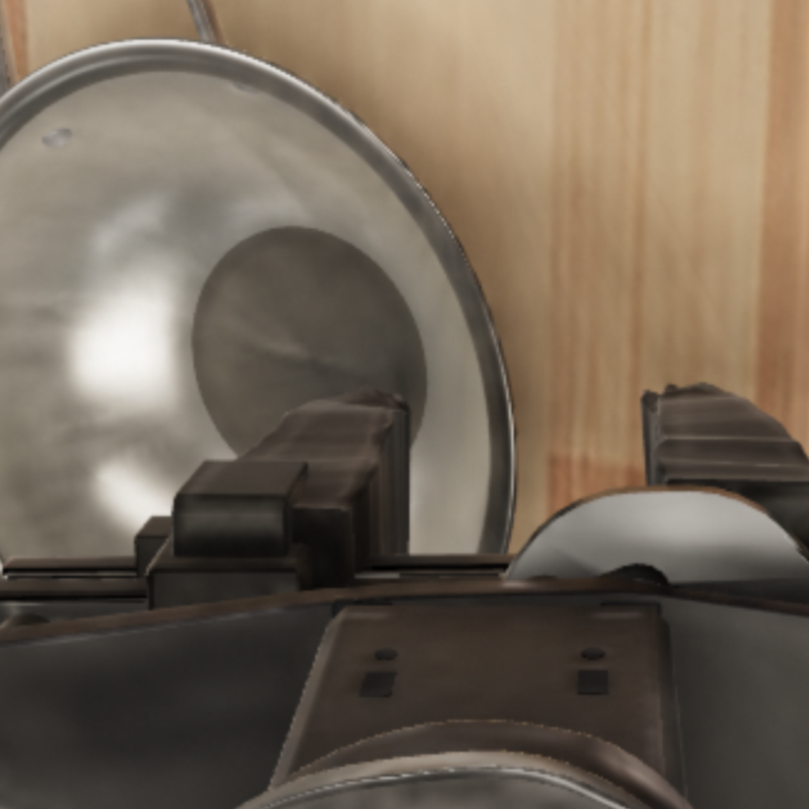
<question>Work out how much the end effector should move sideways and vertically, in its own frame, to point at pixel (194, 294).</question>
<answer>Left by 5.2 cm, up by 1.3 cm.</answer>
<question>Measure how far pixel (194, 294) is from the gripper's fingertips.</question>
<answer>7.4 cm.</answer>
